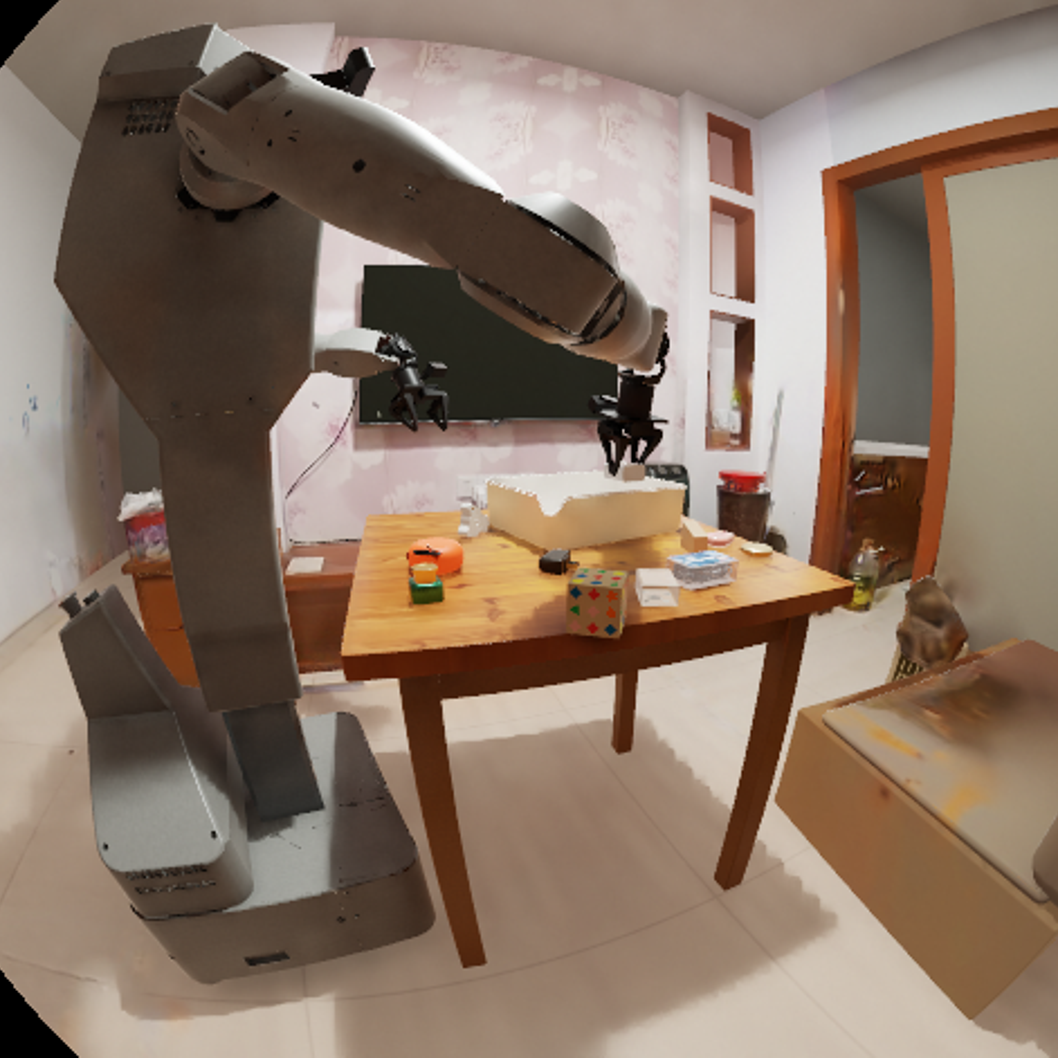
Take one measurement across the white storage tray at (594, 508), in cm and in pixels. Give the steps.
True size ≈ 36.1 cm
Opposite edges: (490, 515), (682, 503)
Apparent size = √((682 - 490)² + (515 - 503)²) = 192 px
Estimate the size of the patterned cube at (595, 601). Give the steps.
True size ≈ 7.1 cm
Opposite edges: (594, 635), (598, 568)
Apparent size = √((598 - 594)² + (635 - 568)²) = 67 px
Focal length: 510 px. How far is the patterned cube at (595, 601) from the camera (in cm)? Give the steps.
Distance = focal length × true size / apparent size = 510 × 7.1 / 67 = 54.0 cm
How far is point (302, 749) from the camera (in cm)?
67.2
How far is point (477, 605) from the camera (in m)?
0.582
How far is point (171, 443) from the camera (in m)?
0.480
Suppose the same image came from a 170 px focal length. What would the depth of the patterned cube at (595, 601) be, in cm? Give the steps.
Distance = focal length × true size / apparent size = 170 × 7.1 / 67 = 18.0 cm
